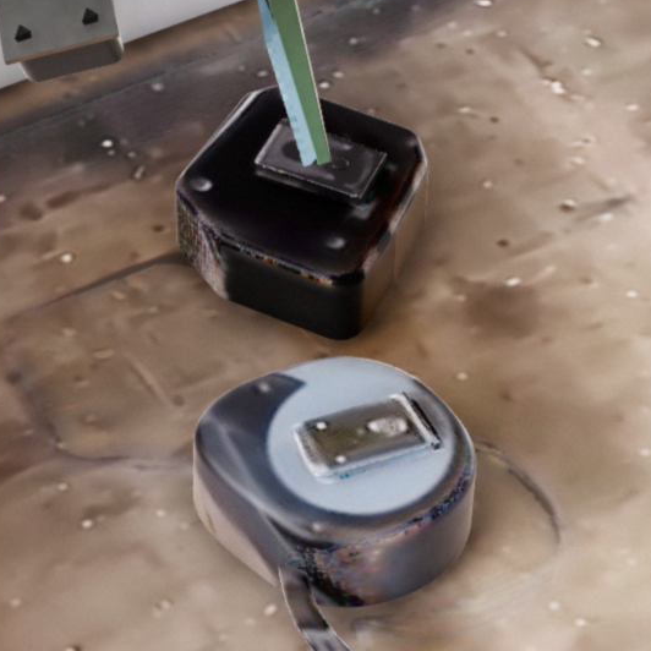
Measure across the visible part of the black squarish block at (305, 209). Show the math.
Physical span ≈ 7.4 cm
Edge pixels: (189, 164), (411, 250)
Apparent span = √((411 − 189)² + (250 − 164)²) = 238 px
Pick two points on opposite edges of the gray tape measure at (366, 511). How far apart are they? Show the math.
Physical span ≈ 7.8 cm
Edge pixels: (250, 379), (429, 583)
Apparent span = √((429 − 250)² + (583 − 379)²) = 271 px
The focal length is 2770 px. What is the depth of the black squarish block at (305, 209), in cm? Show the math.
Depth = focal length × physical span ÷ apparent span = 2770 × 7.4 ÷ 238 = 86.1 cm
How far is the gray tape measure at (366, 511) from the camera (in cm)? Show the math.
Depth = focal length × physical span ÷ apparent span = 2770 × 7.8 ÷ 271 = 79.7 cm
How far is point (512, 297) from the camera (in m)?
0.876
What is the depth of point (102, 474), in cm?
81.2
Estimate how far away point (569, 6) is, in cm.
98.0
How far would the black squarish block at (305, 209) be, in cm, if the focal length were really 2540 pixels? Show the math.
Depth = focal length × physical span ÷ apparent span = 2540 × 7.4 ÷ 238 = 79.0 cm
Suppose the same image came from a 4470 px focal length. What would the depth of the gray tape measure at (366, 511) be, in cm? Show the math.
Depth = focal length × physical span ÷ apparent span = 4470 × 7.8 ÷ 271 = 128.7 cm
